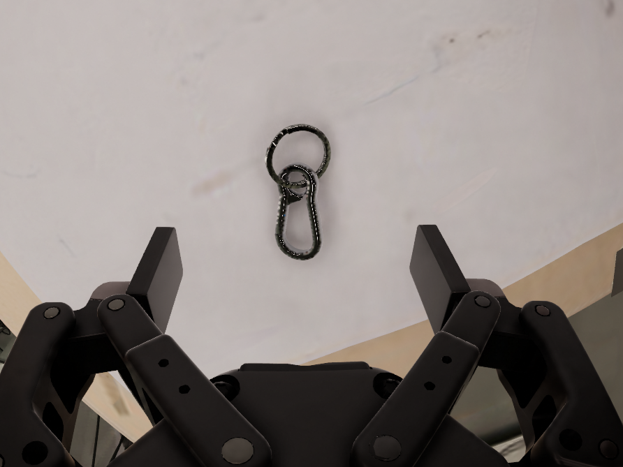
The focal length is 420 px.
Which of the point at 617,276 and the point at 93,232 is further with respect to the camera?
the point at 617,276

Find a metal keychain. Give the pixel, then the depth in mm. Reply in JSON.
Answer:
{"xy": [322, 137], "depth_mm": 175}

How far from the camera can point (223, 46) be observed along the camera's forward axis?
0.16m

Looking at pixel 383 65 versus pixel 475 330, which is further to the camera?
pixel 383 65

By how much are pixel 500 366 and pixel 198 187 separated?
148 millimetres

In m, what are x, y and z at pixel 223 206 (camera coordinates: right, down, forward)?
(-0.042, -0.013, 0.196)

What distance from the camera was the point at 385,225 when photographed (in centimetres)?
20.4

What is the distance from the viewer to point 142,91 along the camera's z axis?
16.5cm

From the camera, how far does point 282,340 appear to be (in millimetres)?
242

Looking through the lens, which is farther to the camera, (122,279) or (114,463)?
(122,279)

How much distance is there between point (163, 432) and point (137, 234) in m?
0.15

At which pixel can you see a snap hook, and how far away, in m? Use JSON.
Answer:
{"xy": [312, 202], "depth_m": 0.183}

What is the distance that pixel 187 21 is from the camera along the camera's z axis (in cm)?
15.1

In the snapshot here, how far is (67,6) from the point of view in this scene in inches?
5.58

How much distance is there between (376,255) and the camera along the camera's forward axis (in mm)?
213

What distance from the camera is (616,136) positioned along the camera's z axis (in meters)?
0.18

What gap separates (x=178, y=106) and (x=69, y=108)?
55 millimetres

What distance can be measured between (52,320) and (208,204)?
11.0 cm

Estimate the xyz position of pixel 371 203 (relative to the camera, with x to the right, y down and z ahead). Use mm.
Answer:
(29, -14, 198)
